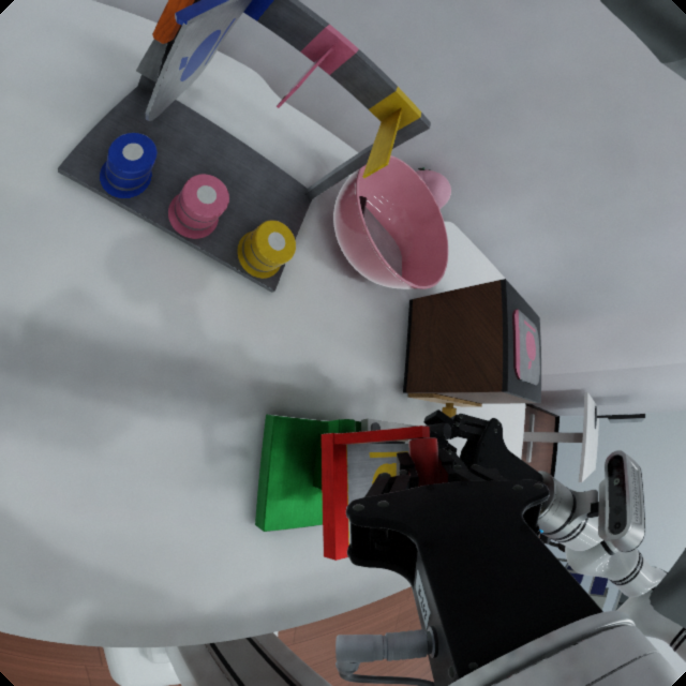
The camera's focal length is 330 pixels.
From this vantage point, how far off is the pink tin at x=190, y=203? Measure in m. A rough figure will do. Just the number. 0.20
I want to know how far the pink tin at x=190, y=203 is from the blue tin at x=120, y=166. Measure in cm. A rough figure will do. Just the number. 6
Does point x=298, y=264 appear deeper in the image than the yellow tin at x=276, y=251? Yes.
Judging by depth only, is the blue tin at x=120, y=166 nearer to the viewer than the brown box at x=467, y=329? Yes.
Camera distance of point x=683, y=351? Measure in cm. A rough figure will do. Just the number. 83
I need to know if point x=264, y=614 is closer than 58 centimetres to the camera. Yes.
